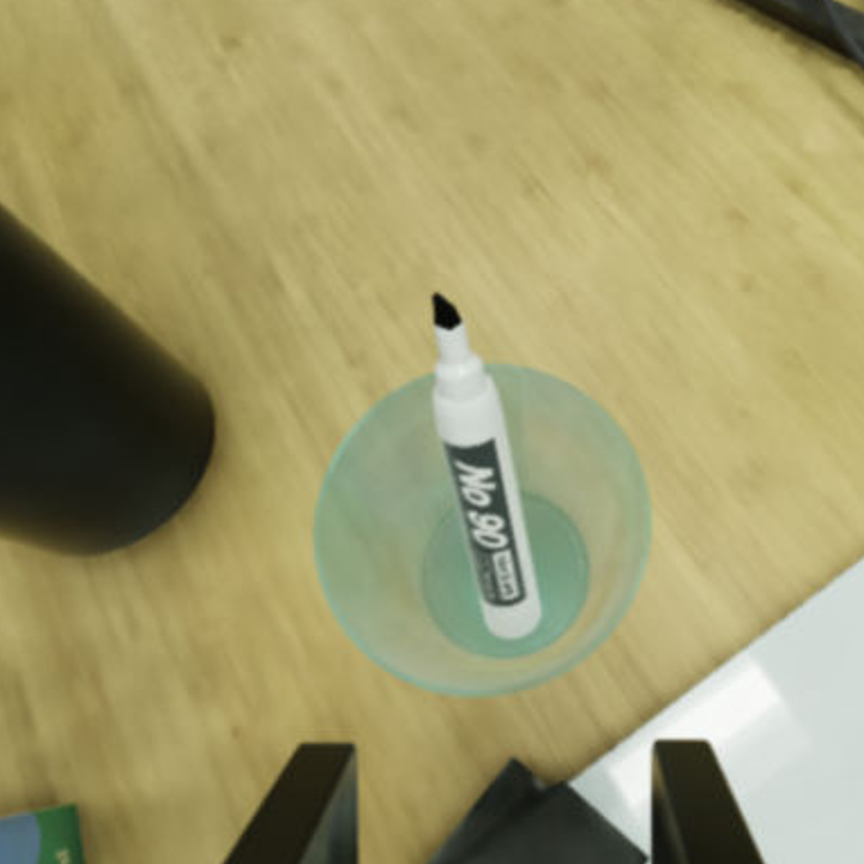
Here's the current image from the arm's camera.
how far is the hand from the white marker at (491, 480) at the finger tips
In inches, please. about 3.6 in
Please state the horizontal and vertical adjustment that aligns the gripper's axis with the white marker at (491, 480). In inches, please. 0.3 in to the left; 1.3 in up
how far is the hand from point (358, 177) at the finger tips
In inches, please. about 10.9 in
